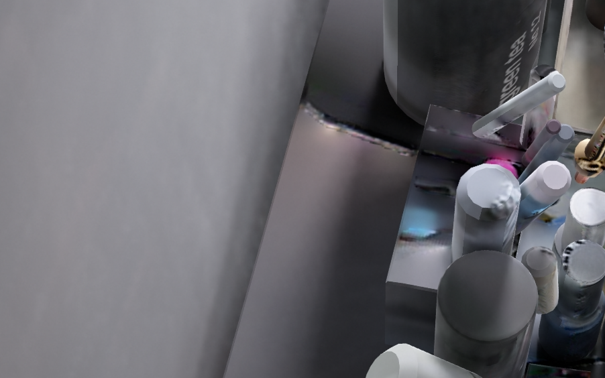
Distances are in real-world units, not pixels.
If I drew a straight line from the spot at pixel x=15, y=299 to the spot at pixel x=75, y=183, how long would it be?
2.3 inches
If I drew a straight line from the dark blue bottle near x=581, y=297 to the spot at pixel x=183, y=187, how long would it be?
6.6 inches
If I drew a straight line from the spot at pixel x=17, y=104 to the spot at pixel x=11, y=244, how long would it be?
1.6 inches
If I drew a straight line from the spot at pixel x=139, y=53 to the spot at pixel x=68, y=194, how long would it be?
3.2 inches
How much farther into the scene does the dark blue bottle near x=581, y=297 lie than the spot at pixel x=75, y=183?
7.0 inches
